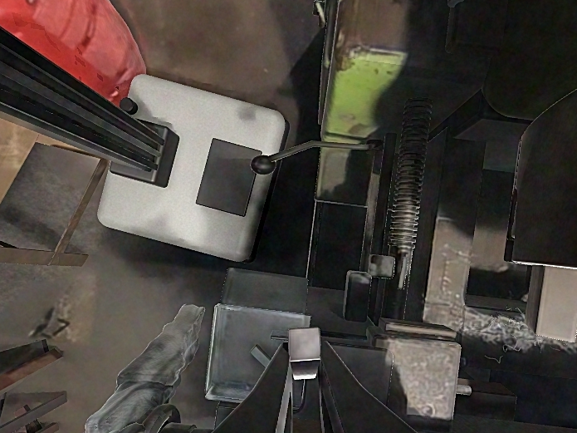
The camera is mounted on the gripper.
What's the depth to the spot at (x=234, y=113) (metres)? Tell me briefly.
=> 0.983 m, roughly.
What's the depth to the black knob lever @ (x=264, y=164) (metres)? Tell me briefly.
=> 0.521 m, roughly.
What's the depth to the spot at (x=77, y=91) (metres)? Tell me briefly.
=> 0.585 m, roughly.
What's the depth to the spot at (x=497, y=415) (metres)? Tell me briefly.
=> 0.350 m, roughly.
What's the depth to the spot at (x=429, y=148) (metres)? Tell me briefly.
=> 0.566 m, roughly.
